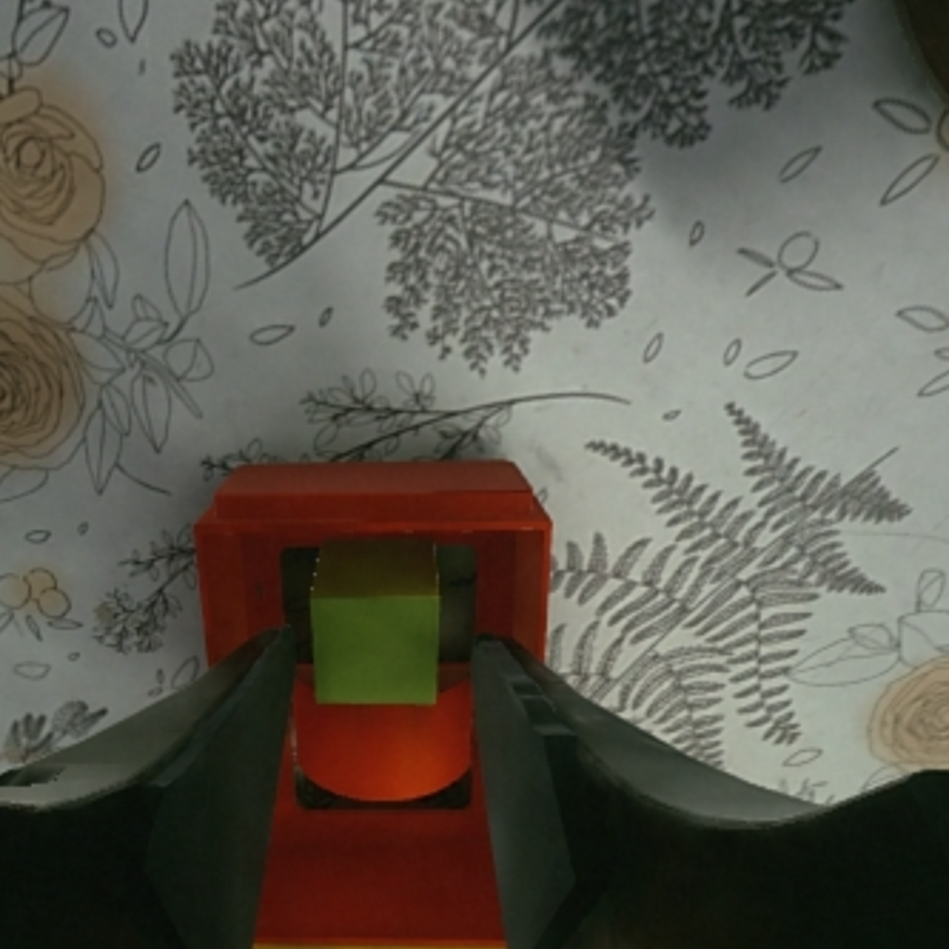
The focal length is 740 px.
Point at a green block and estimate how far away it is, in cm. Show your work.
Pixel: (397, 654)
Edges: (374, 539), (374, 703)
Size in pixels = 703 - 539 = 164 px
Real size ≈ 3.5 cm
Distance from the camera = focal length * real size / size in pixels = 740 * 3.5 / 164 = 15.8 cm
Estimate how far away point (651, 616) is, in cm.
17.4
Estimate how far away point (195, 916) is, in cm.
8.6
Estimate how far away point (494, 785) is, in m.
0.12
